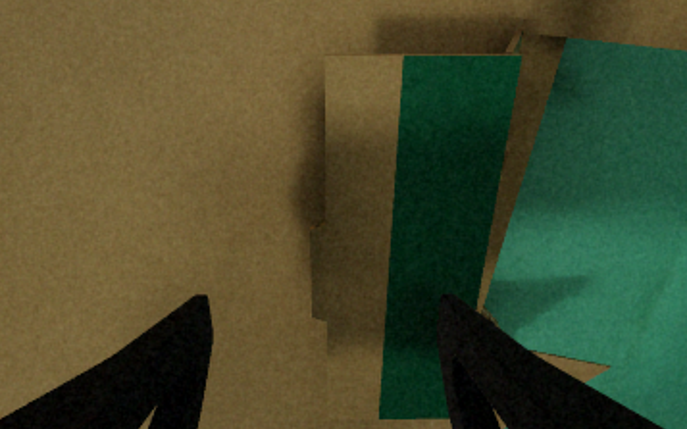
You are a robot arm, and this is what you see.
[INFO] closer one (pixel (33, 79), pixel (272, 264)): pixel (33, 79)
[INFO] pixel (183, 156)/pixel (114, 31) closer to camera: pixel (114, 31)
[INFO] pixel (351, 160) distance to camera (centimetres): 11.3
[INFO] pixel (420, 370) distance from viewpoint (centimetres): 15.1
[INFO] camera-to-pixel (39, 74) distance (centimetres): 13.5
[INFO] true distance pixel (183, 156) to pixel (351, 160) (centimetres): 6.6
